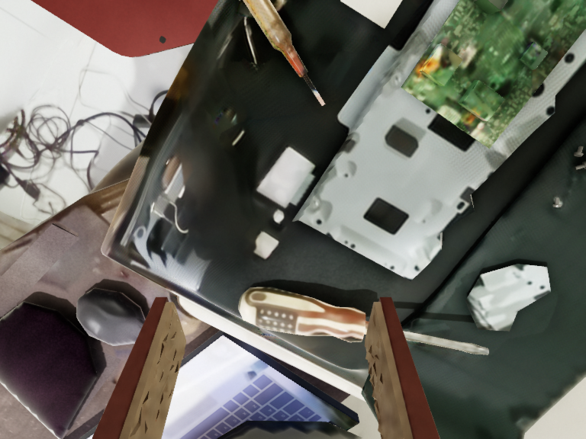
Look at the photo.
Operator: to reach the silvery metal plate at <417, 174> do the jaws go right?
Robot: yes
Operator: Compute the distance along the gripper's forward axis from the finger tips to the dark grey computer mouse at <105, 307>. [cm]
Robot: Roughly 22.6 centimeters ahead of the tips.
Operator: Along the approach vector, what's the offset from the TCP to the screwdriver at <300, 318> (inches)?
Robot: About 4.0 inches along the axis.
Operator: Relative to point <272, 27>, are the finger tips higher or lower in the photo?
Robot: The finger tips are lower in the photo.
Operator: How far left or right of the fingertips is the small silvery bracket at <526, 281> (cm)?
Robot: It comes to 19.5 centimeters right.
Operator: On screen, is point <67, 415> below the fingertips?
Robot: Yes.
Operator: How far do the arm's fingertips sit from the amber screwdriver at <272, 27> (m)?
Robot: Approximately 0.189 meters.
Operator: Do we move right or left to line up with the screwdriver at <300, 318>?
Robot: That's right.
